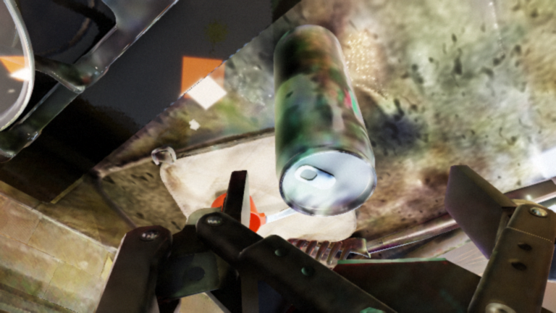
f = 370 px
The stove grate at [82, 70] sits 28 cm from the camera.
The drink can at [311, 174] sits 21 cm from the camera.
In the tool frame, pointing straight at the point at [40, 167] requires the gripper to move down.
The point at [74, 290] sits 45 cm from the camera.
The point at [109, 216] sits 46 cm from the camera.
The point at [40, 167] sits 40 cm from the camera.
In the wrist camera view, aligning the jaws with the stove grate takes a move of 17 cm to the left and 3 cm up.
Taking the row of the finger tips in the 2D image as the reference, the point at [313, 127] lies above it.
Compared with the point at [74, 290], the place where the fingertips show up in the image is higher.
